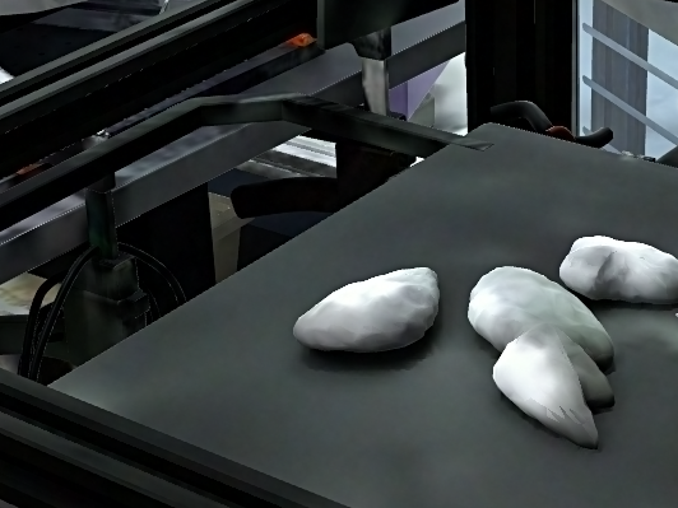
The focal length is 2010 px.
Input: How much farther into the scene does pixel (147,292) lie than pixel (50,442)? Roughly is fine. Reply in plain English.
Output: How much farther pixel (147,292) is than pixel (50,442) from the camera: 84 cm.
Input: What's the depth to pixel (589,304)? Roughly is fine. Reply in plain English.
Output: The distance from the camera to pixel (589,304) comes out to 58 cm.
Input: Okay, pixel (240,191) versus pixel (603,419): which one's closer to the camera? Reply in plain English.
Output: In the depth comparison of pixel (240,191) and pixel (603,419), the closer one is pixel (603,419).
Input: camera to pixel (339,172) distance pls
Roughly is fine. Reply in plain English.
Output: Pixel (339,172) has a depth from the camera of 141 cm.
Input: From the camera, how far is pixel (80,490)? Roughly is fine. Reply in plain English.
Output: The camera sees pixel (80,490) at a depth of 44 cm.
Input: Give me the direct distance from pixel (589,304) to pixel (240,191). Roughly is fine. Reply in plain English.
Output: Pixel (589,304) and pixel (240,191) are 91 cm apart.
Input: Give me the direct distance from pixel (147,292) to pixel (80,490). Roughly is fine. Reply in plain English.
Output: Taking depth into account, pixel (147,292) and pixel (80,490) are 84 cm apart.
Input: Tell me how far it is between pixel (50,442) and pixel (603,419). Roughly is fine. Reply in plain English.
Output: distance from pixel (50,442) to pixel (603,419) is roughly 16 cm
